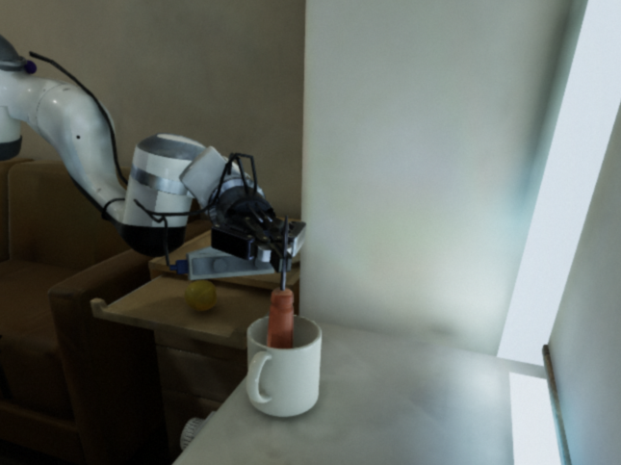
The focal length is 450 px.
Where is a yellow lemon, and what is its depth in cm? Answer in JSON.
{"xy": [195, 293], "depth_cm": 95.0}
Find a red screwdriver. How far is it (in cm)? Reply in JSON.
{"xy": [275, 337], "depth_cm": 53.1}
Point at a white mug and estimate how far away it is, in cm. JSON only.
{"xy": [293, 371], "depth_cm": 52.0}
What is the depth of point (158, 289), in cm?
108.9
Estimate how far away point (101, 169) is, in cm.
75.4
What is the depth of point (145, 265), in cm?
126.8
